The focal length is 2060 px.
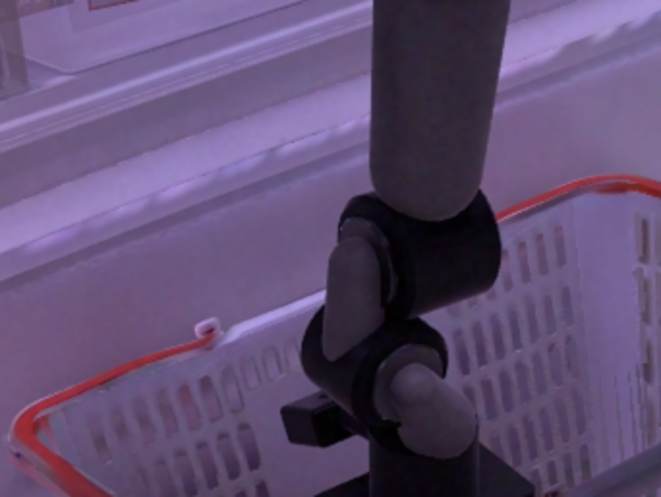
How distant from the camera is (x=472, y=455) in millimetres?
1043

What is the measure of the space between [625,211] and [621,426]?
0.153m

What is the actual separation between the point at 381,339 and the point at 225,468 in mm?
317

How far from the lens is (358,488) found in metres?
1.079

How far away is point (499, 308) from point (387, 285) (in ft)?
1.358

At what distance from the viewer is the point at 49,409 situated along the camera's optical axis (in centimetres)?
120.7

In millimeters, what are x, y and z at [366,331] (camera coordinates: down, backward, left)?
(39, -978, -17)

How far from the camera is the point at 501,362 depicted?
1.377 metres

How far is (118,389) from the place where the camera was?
1.217 m

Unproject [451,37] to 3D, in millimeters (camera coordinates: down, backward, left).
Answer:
(-91, -900, -52)

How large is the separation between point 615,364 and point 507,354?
93 mm

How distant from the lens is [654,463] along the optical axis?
1.035 metres

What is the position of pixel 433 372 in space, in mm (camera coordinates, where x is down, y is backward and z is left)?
(60, -995, -50)

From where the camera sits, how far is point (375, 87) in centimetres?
93.6

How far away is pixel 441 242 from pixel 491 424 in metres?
0.435

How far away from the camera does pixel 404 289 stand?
96.2cm

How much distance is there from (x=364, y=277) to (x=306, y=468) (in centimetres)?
35.7

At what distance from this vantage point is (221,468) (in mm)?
1263
